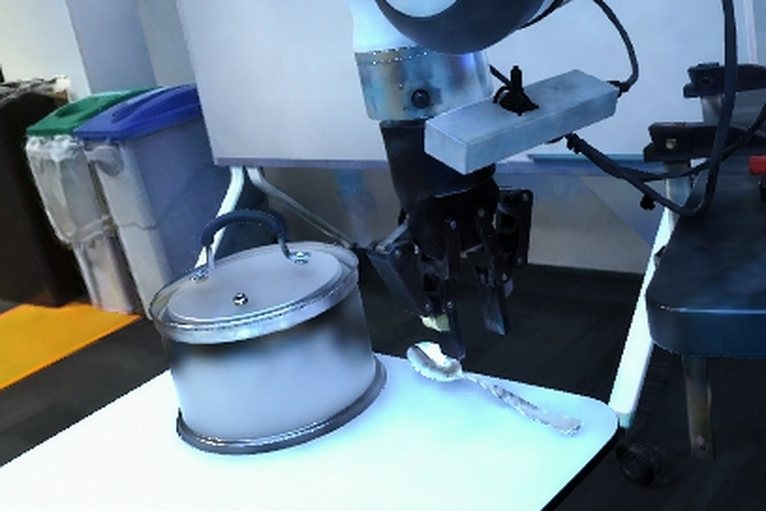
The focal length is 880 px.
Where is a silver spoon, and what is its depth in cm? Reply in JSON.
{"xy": [419, 359], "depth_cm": 71.2}
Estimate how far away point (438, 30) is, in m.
0.45
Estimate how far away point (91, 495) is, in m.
0.63
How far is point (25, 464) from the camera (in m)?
0.69
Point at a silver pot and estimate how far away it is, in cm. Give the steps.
Pixel: (297, 378)
Opposite edges: (178, 403), (373, 353)
Span in the image = √((373 − 178)² + (403 − 353)²) = 201 px
True span ≈ 15.4 cm
Distance from the camera = focal length × true span ÷ span in the image = 880 × 15.4 ÷ 201 = 67.4 cm
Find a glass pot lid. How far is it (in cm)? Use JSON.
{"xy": [220, 310], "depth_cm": 63.7}
